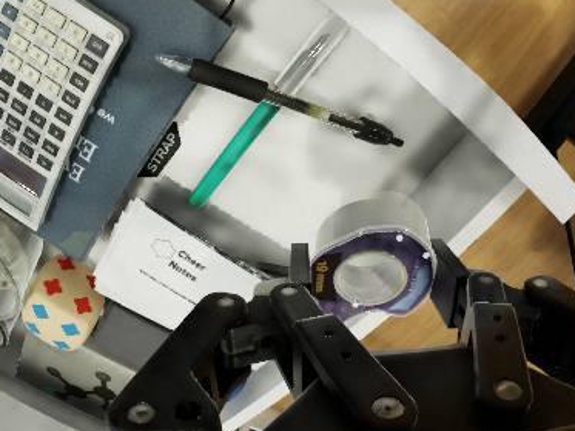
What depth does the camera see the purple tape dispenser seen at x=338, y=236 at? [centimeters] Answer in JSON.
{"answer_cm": 15.1}

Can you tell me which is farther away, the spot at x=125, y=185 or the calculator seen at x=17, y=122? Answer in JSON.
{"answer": "spot at x=125, y=185"}

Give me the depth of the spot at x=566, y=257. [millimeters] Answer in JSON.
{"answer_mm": 955}

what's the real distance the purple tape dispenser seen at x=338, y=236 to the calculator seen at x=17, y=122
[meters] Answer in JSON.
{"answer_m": 0.171}

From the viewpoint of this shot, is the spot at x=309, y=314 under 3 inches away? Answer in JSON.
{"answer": false}

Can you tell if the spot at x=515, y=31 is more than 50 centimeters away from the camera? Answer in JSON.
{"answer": true}

